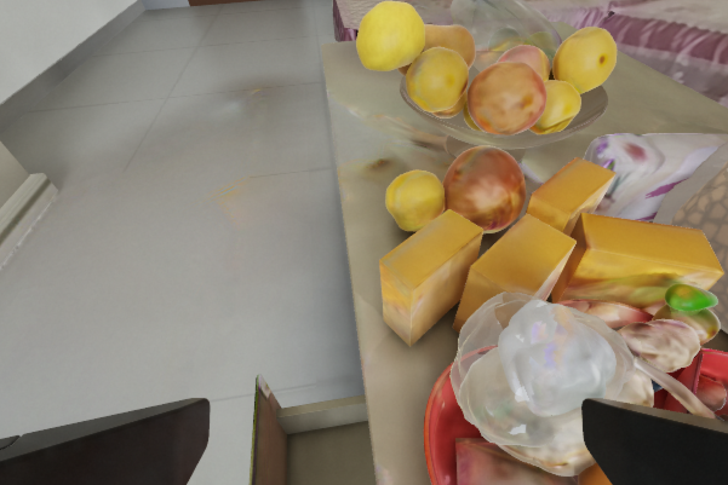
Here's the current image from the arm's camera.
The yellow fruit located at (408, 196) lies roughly 315 mm from the fingertips.
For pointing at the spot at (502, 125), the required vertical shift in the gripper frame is up.
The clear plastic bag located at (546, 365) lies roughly 147 mm from the fingertips.
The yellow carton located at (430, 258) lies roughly 217 mm from the fingertips.
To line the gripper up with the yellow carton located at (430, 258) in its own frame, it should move 43 mm right and 44 mm up.
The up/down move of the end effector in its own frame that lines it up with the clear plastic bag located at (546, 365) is 17 mm down.
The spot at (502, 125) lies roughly 406 mm from the fingertips.
